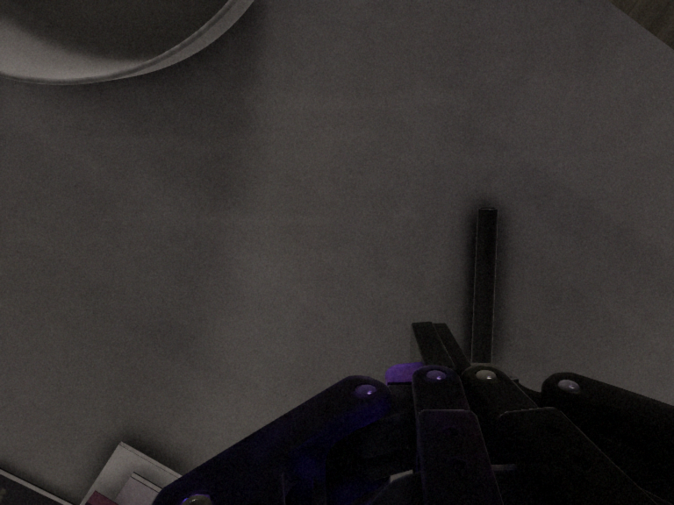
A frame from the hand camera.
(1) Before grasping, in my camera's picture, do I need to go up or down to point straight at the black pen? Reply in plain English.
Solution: To face the black pen head-on, the arm should shift in its camera frame up.
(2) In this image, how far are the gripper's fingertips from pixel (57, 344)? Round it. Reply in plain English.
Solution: From the end effector fingertips to pixel (57, 344) it is 0.20 m.
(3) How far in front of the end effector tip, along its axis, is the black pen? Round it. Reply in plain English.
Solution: To be level with the black pen, the gripper must still advance 0.07 m.
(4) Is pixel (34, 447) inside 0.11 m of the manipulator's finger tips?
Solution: No
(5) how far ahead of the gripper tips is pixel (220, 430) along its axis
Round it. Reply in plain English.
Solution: The approach depth from the fingertips to pixel (220, 430) is about 0.08 m.
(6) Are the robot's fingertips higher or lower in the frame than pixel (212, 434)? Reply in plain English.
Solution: In the frame, the robot's fingertips appear higher than pixel (212, 434).
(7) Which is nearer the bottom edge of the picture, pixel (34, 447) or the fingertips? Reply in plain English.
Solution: Pixel (34, 447) is closer to the bottom edge than the fingertips.
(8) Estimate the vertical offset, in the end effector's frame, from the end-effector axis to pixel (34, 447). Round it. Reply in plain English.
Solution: For the arm to point straight at pixel (34, 447), its up/down shift in gripper coordinates is 0.10 m down.
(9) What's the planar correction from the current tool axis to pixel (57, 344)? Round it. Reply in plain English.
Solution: The sideways and vertical offset from the gripper's axis to pixel (57, 344) is 0.18 m left and 0.04 m down.
